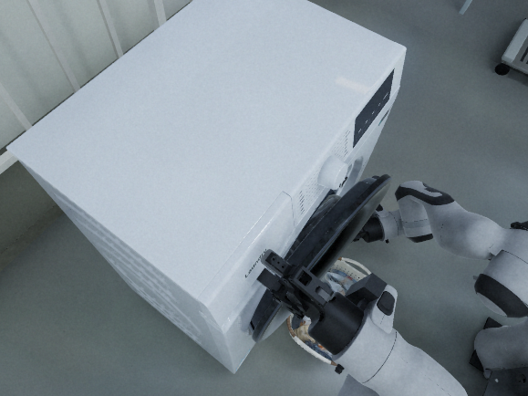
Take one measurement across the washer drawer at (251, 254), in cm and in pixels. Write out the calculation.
True span ≈ 20.4 cm
Edge pixels: (206, 316), (291, 201)
Apparent span = √((291 − 206)² + (316 − 201)²) = 143 px
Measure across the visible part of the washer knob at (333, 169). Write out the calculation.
True span ≈ 4.9 cm
Edge pixels: (326, 186), (339, 159)
Apparent span = √((339 − 326)² + (186 − 159)²) = 30 px
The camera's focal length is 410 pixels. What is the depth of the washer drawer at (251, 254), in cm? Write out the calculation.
Depth = focal length × true span / apparent span = 410 × 20.4 / 143 = 58.5 cm
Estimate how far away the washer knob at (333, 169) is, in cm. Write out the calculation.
Depth = focal length × true span / apparent span = 410 × 4.9 / 30 = 67.0 cm
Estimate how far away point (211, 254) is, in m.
0.57
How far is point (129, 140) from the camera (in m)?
0.66
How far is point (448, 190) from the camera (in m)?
1.61
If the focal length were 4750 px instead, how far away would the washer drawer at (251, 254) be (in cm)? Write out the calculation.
Depth = focal length × true span / apparent span = 4750 × 20.4 / 143 = 677.6 cm
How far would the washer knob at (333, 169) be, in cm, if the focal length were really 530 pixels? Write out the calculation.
Depth = focal length × true span / apparent span = 530 × 4.9 / 30 = 86.6 cm
